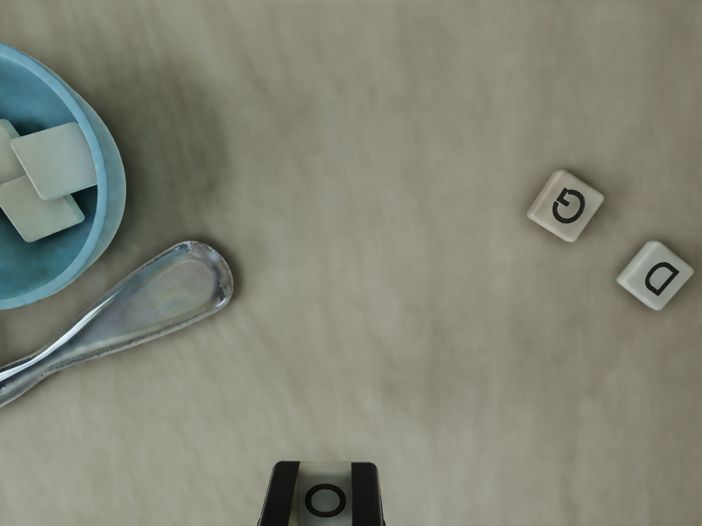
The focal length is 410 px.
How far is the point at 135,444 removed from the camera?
0.158 metres

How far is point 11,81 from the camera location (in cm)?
12.2

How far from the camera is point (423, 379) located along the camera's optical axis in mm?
156

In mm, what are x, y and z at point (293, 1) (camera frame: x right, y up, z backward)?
(-18, 83, -130)

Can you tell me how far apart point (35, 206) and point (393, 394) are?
13.6cm

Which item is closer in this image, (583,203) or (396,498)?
(583,203)

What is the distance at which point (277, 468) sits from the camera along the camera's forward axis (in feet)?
0.368

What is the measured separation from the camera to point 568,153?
0.462 feet

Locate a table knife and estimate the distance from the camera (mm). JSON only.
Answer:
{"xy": [171, 294], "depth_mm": 140}

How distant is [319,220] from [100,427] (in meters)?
0.115

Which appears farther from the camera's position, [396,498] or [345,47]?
[396,498]

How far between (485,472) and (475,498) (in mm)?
12

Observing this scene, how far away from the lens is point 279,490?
104 mm

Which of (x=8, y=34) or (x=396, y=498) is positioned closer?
(x=8, y=34)

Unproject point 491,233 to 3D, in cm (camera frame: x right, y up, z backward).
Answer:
(5.0, 1.0, -14.6)

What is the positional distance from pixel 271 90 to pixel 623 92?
0.384ft

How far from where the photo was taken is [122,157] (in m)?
0.138

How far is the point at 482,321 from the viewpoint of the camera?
0.152 meters
